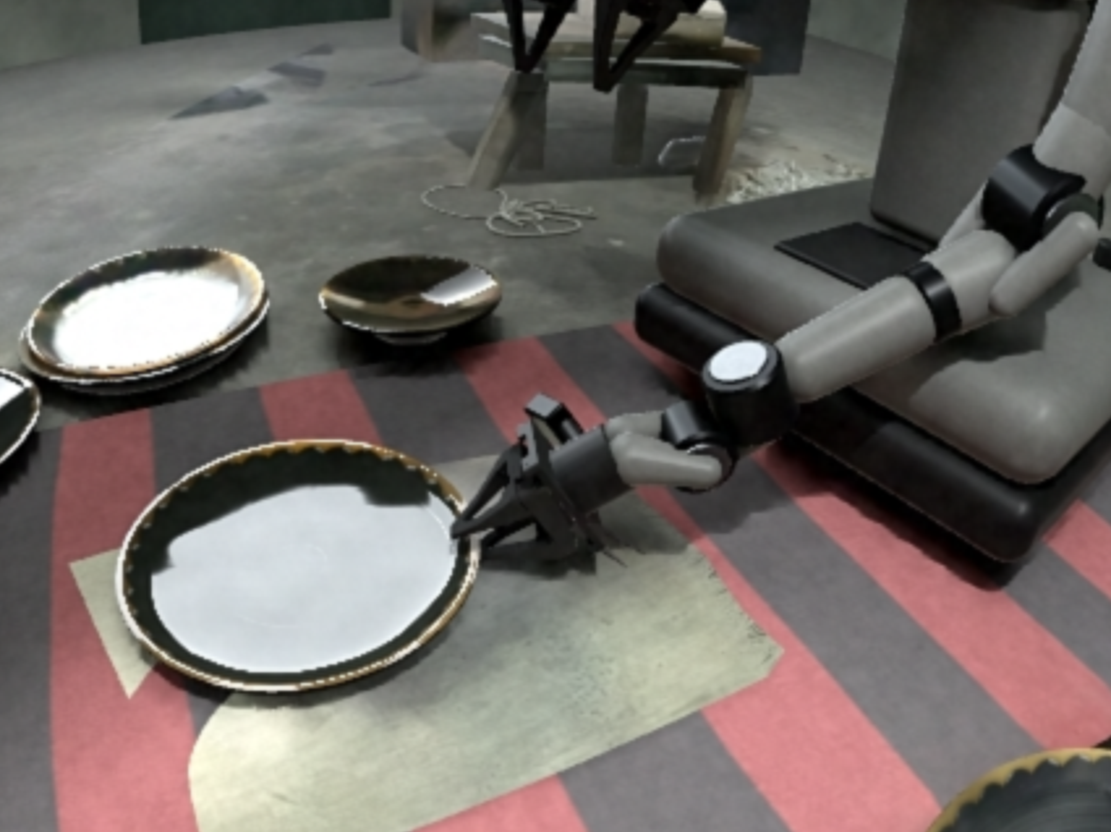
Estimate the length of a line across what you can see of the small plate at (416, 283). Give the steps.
Physical size ≈ 21.6 cm
Edges: (319, 295), (501, 295)
Size in the image = 501 - 319 = 182 px
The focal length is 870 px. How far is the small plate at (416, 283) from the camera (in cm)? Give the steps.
Depth = focal length * physical size / size in the image = 870 * 21.6 / 182 = 103.3 cm
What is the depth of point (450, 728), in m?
0.571
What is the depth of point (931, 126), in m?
0.754
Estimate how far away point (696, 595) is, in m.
0.698
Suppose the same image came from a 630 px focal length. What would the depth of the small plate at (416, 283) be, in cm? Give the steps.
Depth = focal length * physical size / size in the image = 630 * 21.6 / 182 = 74.8 cm
